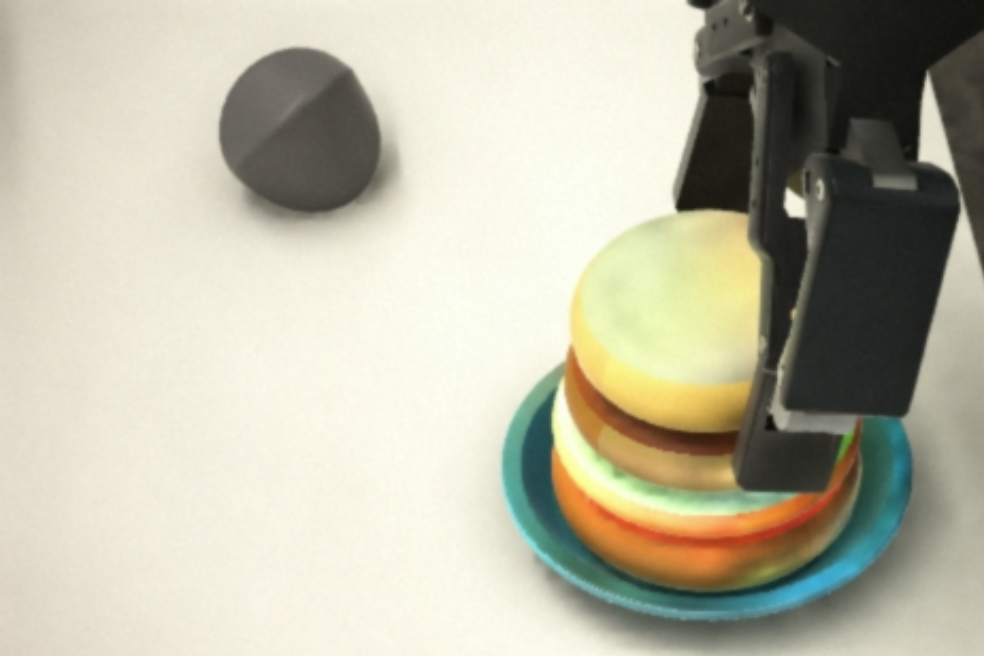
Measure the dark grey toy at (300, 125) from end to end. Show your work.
Physical size ≈ 4.1 cm
Edges: (300, 46), (300, 210)
Size in the image = 210 - 46 = 164 px
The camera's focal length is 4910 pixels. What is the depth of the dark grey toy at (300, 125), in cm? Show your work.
Depth = focal length × physical size / size in the image = 4910 × 4.1 / 164 = 122.8 cm
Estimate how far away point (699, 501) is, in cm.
110.2
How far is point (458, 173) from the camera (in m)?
1.234
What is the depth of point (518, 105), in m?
1.254
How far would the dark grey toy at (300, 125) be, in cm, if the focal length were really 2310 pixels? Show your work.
Depth = focal length × physical size / size in the image = 2310 × 4.1 / 164 = 57.8 cm
